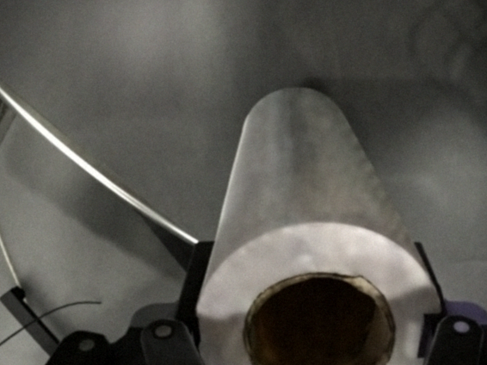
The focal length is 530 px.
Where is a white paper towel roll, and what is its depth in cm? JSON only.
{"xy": [292, 334], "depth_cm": 16.4}
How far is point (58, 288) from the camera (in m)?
1.433
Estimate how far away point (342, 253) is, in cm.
12.4
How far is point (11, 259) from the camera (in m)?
1.403
